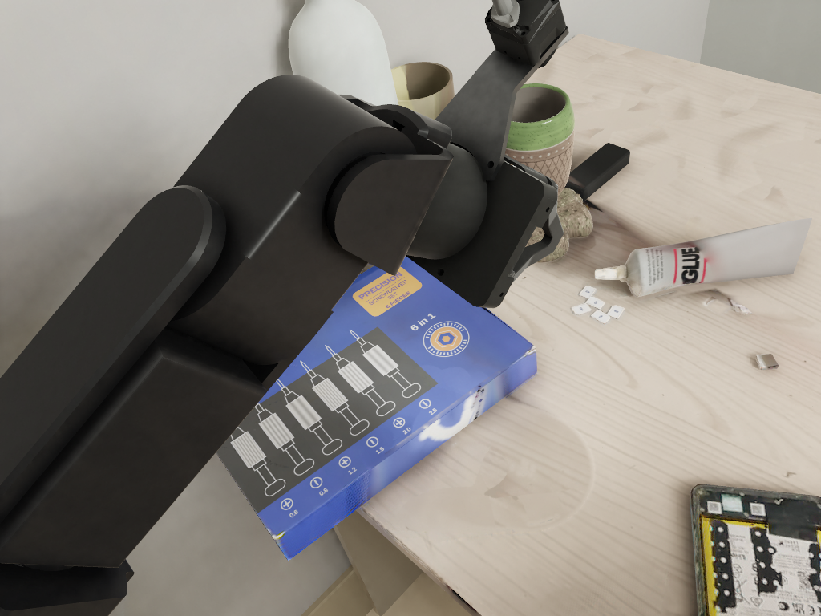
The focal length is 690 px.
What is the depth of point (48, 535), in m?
0.26
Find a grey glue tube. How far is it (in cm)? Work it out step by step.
Pixel: (713, 265)
Edges: (605, 279), (803, 245)
Span in pixels = √((803 − 605)² + (279 − 245)²) = 201 px
Real span ≈ 14.2 cm
Distance from the camera = focal length × real span / span in pixels = 690 × 14.2 / 201 = 48.7 cm
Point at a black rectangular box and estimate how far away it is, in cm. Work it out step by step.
Pixel: (598, 172)
Edges: (587, 158), (607, 181)
Span in pixels = √((607 − 587)² + (181 − 158)²) = 30 px
Real span ≈ 2.9 cm
Distance from the camera = focal length × real span / span in pixels = 690 × 2.9 / 30 = 66.7 cm
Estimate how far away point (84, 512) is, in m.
0.26
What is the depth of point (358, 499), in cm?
44.1
